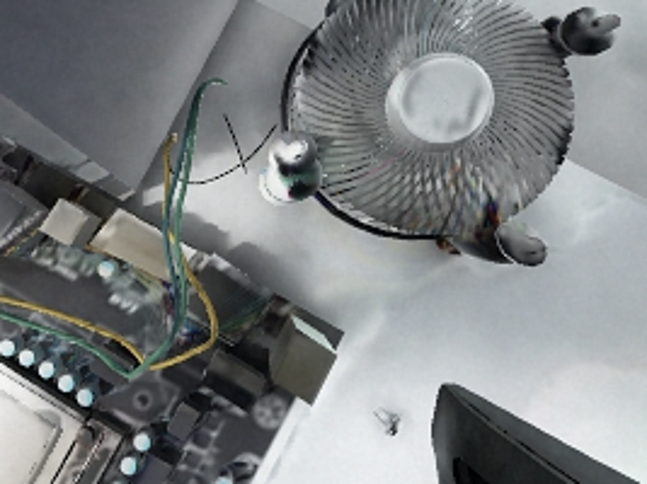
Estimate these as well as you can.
Checking: how far is the spot at (190, 468) from the silver cpu cooler at (447, 185)?
approx. 0.138 metres
What depth would a depth sensor at the camera report for the silver cpu cooler at (447, 185)?
approx. 0.172 metres
Which would the camera see as farther away: the spot at (1, 35) or the spot at (117, 219)?
the spot at (117, 219)
Checking: how far is the spot at (476, 187) from my camera right now?
approx. 0.174 metres
Can you measure the spot at (476, 187) to the spot at (18, 264)?
approx. 0.170 metres
how far between the spot at (236, 306) and the spot at (536, 112)
approx. 0.122 metres
Looking at this photo, what's the depth of the spot at (190, 468)?
approx. 0.184 metres
